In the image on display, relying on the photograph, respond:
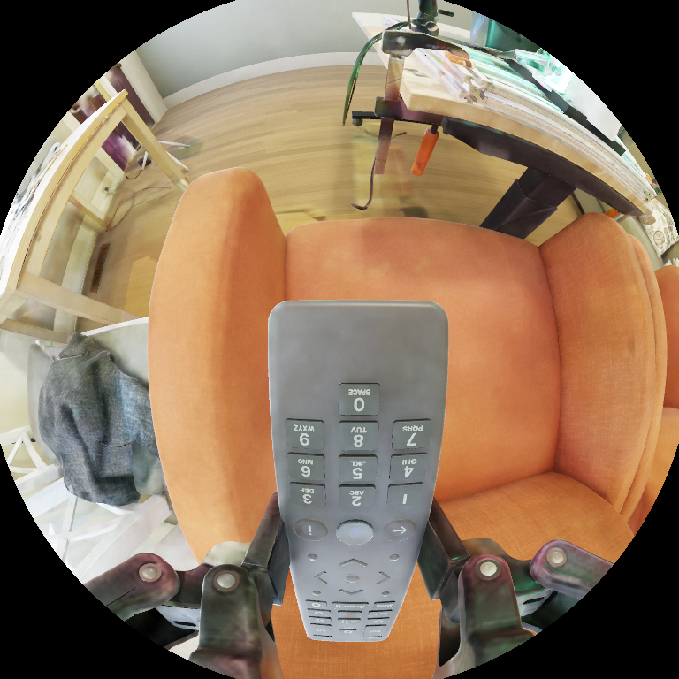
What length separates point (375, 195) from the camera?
3.250 feet

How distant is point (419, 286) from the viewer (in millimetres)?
381

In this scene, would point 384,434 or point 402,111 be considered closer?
point 384,434

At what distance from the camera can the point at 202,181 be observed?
0.200m

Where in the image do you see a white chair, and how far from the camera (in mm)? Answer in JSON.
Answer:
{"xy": [132, 520], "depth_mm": 240}

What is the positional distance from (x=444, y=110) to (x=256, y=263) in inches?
11.33

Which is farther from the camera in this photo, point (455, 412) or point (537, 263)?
point (537, 263)

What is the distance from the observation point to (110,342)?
384 mm

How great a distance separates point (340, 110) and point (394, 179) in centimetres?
82.0

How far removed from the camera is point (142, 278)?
0.961m

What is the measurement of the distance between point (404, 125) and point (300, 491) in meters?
1.823

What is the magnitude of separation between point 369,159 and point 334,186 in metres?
0.284

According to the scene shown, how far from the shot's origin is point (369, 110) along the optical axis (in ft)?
3.776

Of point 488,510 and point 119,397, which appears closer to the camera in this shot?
point 488,510

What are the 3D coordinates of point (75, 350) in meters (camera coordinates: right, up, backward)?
(-0.612, -0.026, -0.327)

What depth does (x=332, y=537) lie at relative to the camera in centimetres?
5.7

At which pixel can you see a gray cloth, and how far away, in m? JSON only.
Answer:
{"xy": [87, 446], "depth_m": 0.250}

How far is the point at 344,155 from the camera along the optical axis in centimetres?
105.1

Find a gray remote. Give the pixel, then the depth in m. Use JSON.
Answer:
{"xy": [374, 372], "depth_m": 0.057}

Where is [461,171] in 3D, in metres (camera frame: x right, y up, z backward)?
(0.686, 0.939, -1.026)
